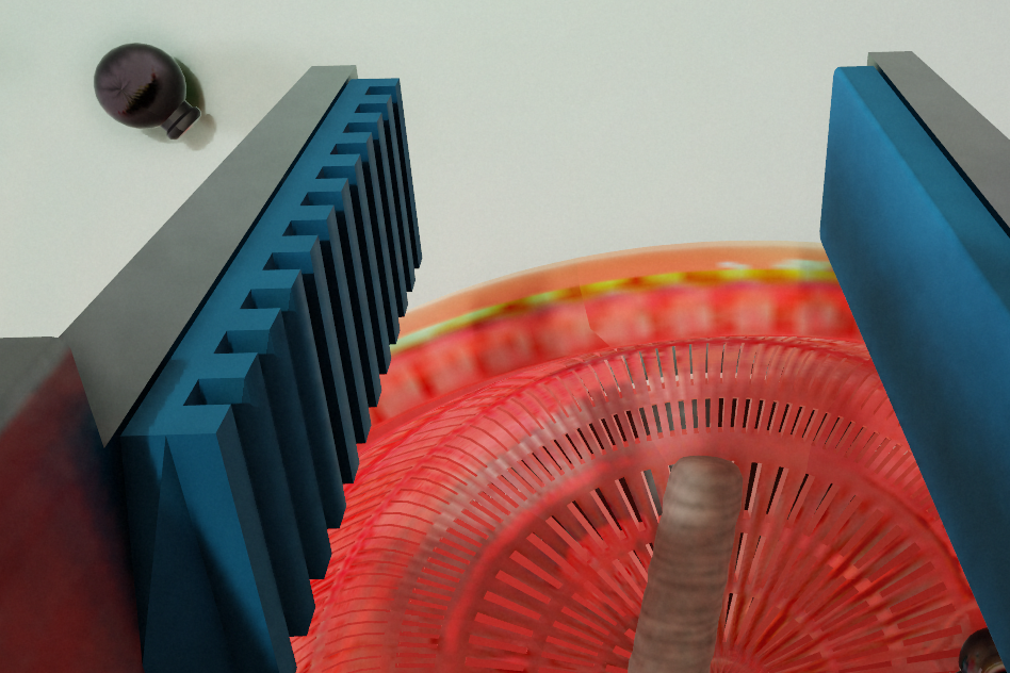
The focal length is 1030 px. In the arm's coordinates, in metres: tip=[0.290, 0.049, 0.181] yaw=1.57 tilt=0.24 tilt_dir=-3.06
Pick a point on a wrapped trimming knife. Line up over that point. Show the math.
Wrapped trimming knife: pixel (681, 537)
Spot straight below the gripper: (619, 65)
Gap right in the image ≈ 0.010 m
Gap up in the image ≈ -0.096 m
Image right, in the arm's axes = (cos(yaw), sin(yaw)) = (cos(1.57), sin(1.57)) = (0.001, 1.000)
Image up, in the arm's axes = (-sin(yaw), cos(yaw)) = (-1.000, 0.001)
Move = gap right × image right + gap up × image up = 0.010 × (0.001, 1.000) + (-0.096) × (-1.000, 0.001) = (0.096, 0.010) m
Goal = tip + move = (0.290, 0.049) + (0.096, 0.010) = (0.386, 0.059) m
Length of the move = √(0.096² + 0.010²) = 0.097 m
Already lined up (within 0.02 m)? 0.097 ≥ 0.02, so no
